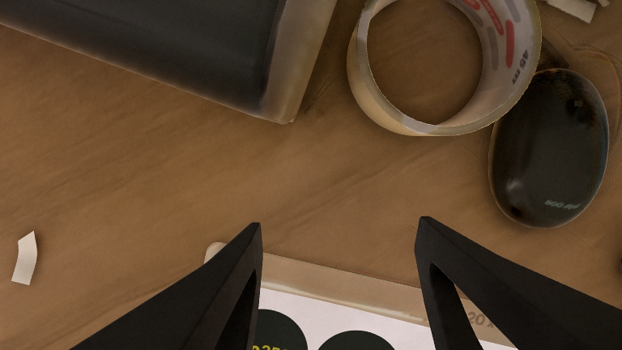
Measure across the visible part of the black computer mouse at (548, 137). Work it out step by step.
True span ≈ 9.2 cm
Endpoints: (548, 69), (548, 228)
Apparent span = 228 - 69 = 159 px
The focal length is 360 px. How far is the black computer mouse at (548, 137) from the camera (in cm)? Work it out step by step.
Distance from the camera = focal length * true span / apparent span = 360 * 9.2 / 159 = 20.8 cm
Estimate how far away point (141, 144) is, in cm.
22.9
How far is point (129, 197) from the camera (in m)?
0.23
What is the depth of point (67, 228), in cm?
23.5
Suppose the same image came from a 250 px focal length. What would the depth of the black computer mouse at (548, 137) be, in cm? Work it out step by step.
Distance from the camera = focal length * true span / apparent span = 250 * 9.2 / 159 = 14.5 cm
